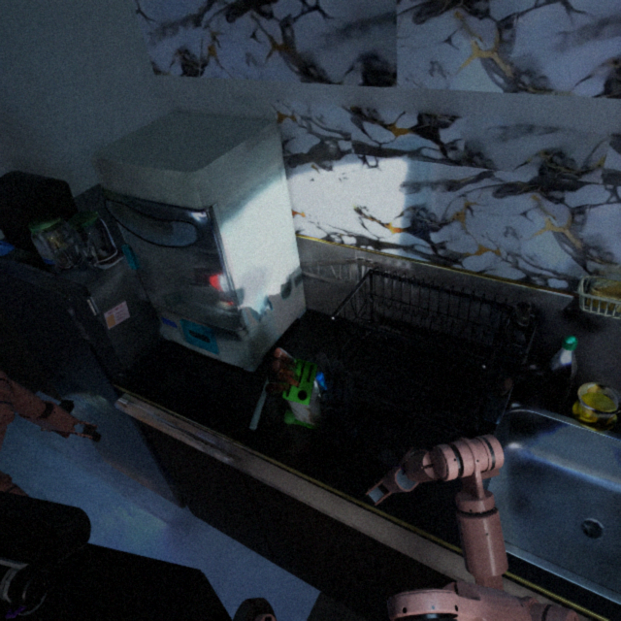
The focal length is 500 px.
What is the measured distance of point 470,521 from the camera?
30.92 inches

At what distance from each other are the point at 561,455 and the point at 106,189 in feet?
4.648

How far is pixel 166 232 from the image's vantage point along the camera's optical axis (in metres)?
1.277

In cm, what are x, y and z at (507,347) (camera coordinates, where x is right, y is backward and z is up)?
(46.3, -116.5, -8.8)

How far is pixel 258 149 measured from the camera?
128.5cm

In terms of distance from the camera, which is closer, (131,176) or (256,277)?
(131,176)

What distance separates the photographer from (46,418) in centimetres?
107.5

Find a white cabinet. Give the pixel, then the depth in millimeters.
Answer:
[190,230], 1228 millimeters

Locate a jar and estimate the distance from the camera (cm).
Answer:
[58, 247], 145.0 cm

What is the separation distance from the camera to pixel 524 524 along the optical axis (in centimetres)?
125.0

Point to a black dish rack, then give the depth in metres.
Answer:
(446,353), 1.132 metres

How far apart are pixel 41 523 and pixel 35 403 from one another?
2.221 feet

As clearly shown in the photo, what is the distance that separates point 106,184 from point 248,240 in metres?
0.401

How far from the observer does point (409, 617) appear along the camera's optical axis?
1.847ft

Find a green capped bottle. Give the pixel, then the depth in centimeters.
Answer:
(560, 362), 124.5 centimeters

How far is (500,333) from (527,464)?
0.457 m

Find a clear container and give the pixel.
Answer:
[98,248]

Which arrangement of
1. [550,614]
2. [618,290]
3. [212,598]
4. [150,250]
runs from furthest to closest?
[150,250], [618,290], [550,614], [212,598]

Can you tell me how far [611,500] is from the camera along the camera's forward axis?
4.164ft

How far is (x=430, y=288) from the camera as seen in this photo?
1.311 meters

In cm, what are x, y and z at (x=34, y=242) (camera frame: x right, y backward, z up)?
(-79.9, -143.9, 19.8)

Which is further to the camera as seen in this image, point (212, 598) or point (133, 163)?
point (133, 163)
